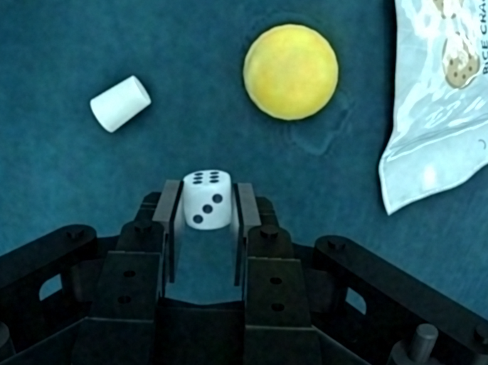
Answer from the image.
The end effector reaches the yellow round toy with its fingertips after moving 3.7 centimeters right, 4.6 centimeters up and 4.9 centimeters forward.
Compared with the jaws, the snack bag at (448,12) is off to the right.
To be level with the snack bag, the gripper must still advance 4.3 centimeters.
